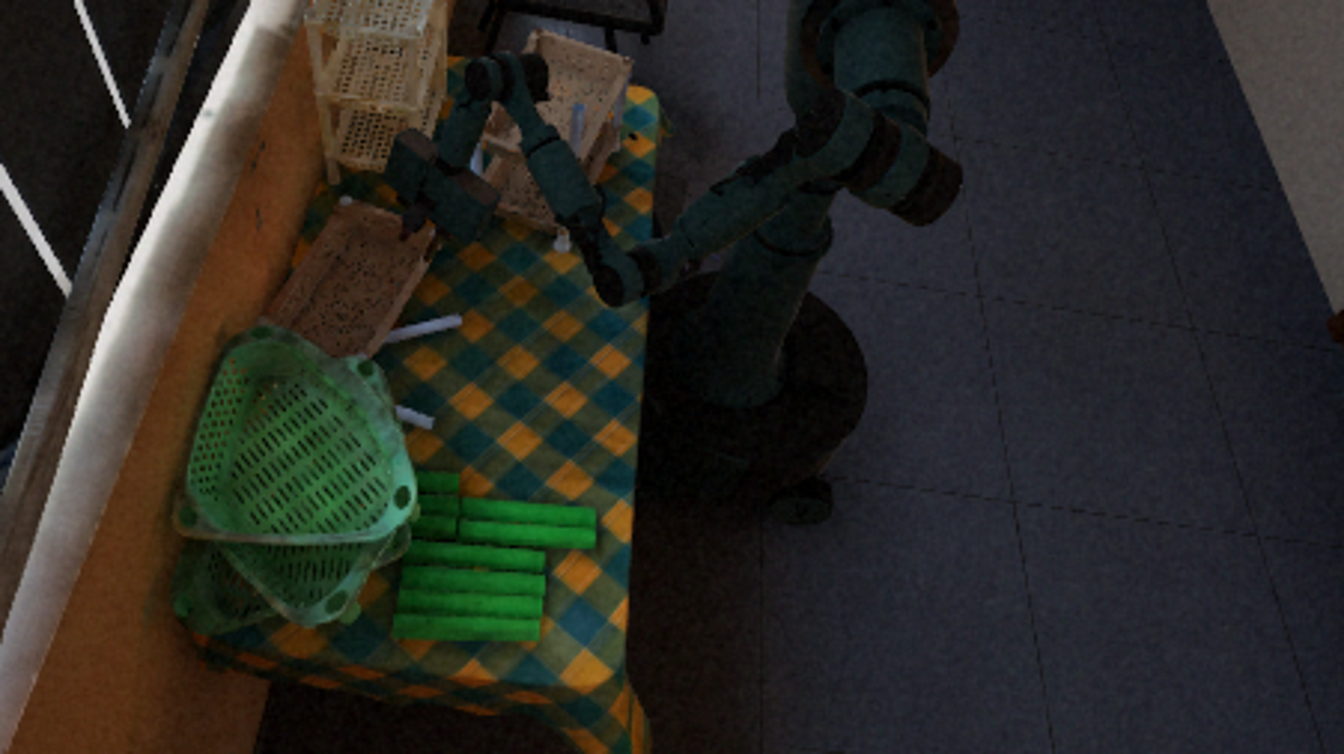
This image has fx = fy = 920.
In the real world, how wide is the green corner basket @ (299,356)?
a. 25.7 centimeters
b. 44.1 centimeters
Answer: a. 25.7 centimeters
